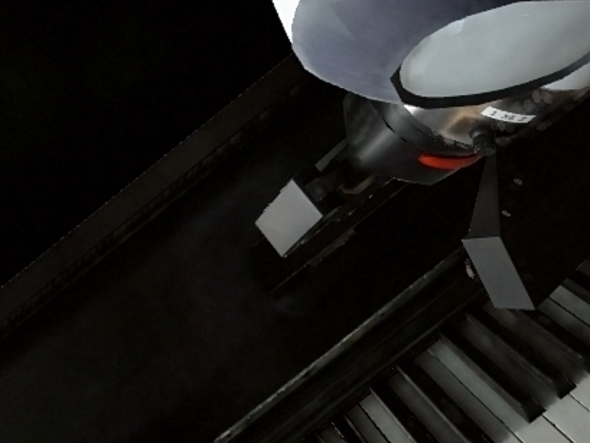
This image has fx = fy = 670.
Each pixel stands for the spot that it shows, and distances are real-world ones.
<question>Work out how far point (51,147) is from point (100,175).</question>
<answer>47 mm.</answer>
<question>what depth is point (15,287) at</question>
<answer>454 mm.</answer>
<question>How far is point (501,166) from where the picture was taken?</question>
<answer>312 mm.</answer>
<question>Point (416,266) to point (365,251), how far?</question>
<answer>41 mm.</answer>
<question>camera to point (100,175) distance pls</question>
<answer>529 mm.</answer>
